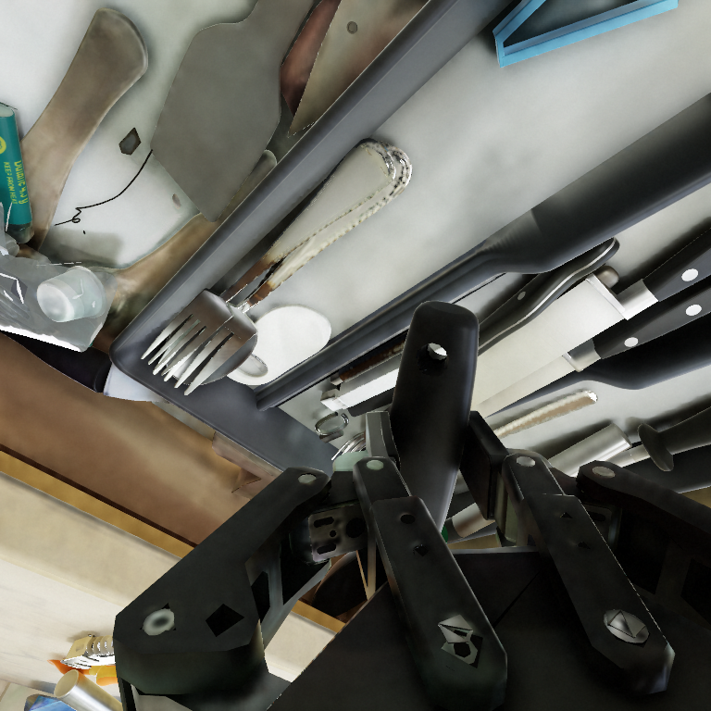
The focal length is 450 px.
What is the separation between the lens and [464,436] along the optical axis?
15.2cm

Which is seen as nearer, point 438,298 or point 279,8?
point 279,8

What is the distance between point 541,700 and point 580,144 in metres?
0.224

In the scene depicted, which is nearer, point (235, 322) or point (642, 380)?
point (642, 380)

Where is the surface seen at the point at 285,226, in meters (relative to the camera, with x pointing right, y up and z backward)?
(-0.041, 0.076, -0.266)

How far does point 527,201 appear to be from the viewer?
0.770 feet

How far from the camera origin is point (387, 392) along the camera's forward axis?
1.155ft

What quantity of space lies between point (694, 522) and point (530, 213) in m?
0.178

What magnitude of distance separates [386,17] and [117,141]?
0.530ft

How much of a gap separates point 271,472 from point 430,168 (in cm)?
28.7

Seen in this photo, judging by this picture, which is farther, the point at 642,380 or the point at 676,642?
the point at 642,380

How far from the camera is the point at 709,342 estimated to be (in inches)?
9.76

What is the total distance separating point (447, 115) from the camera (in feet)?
0.696

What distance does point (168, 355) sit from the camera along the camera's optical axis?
1.035ft

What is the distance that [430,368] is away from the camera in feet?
0.463

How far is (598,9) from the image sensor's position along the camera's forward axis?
7.03 inches

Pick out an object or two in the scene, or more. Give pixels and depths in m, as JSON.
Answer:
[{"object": "fork", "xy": [356, 168], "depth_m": 0.227}, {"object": "white oval utensil", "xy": [305, 327], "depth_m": 0.314}, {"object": "wooden spatula", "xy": [45, 170], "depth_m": 0.266}, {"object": "grey spatula", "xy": [223, 82], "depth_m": 0.217}]

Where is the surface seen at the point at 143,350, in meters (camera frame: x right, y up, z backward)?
(-0.153, 0.004, -0.327)
